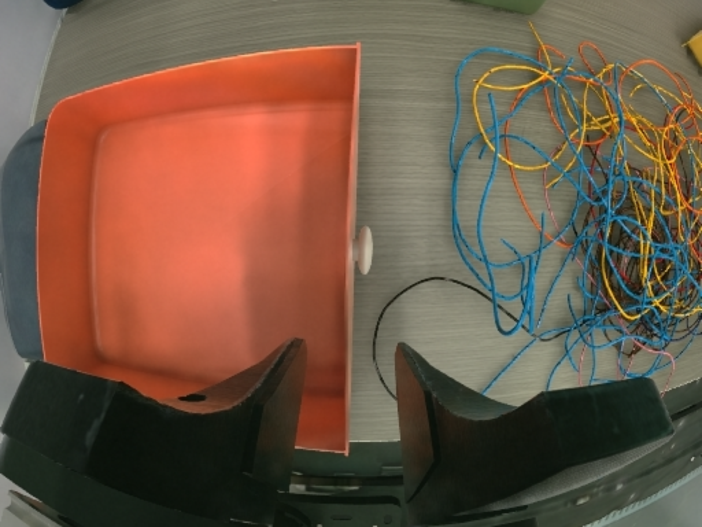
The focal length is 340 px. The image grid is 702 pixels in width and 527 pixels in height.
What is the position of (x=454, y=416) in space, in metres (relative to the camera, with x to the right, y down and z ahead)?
(0.021, 0.031, 0.061)

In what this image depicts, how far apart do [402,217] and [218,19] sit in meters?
0.20

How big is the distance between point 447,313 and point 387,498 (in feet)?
0.48

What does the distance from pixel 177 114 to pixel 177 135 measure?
0.047 ft

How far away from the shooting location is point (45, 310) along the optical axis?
15.1 centimetres

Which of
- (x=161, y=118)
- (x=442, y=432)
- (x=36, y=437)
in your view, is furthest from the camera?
(x=161, y=118)

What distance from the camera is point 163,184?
19.7cm

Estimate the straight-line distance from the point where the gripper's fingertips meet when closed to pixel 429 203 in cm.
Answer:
10.3

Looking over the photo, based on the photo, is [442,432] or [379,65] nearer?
[442,432]

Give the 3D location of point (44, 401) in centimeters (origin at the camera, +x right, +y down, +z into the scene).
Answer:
(-3.6, 1.6, 2.5)

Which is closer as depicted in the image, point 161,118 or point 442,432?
point 442,432

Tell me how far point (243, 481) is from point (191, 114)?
0.692 ft

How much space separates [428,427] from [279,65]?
162 mm

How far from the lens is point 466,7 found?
0.19 meters

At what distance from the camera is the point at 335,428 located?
0.514 feet

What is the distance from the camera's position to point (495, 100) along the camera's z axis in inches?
7.63

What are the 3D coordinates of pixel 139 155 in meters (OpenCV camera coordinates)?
(-0.149, -0.076, 0.196)

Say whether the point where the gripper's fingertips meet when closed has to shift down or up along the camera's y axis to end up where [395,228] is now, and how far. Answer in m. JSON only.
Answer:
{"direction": "up", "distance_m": 0.051}

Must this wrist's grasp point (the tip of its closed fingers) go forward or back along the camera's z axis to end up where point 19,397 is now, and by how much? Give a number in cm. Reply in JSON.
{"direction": "back", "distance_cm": 11.1}

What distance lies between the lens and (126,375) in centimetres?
18.8

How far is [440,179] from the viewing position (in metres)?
0.20

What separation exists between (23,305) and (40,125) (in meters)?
0.15

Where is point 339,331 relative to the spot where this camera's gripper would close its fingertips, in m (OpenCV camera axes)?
(-0.007, 0.011, 0.065)

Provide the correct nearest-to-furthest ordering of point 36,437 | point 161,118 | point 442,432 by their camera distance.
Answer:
point 36,437 < point 442,432 < point 161,118

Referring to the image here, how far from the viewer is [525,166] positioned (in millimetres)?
196

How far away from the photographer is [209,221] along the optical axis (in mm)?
198

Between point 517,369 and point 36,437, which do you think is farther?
point 517,369
